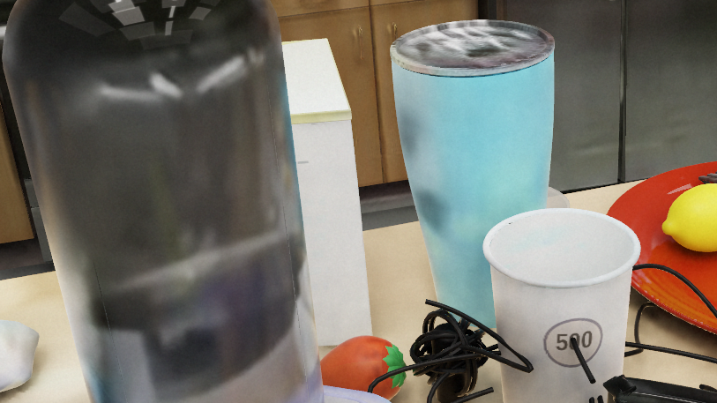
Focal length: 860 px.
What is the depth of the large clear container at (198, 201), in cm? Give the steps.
Real size ~ 8.7 cm
Edges: (42, 220), (298, 189)
Size in pixels = sqrt((298 - 42)**2 + (220 - 189)**2) = 258 px
Distance from the camera = focal length * real size / size in pixels = 860 * 8.7 / 258 = 29.0 cm
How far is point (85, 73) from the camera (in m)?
0.26
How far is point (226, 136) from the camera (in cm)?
27.5
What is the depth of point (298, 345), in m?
0.32
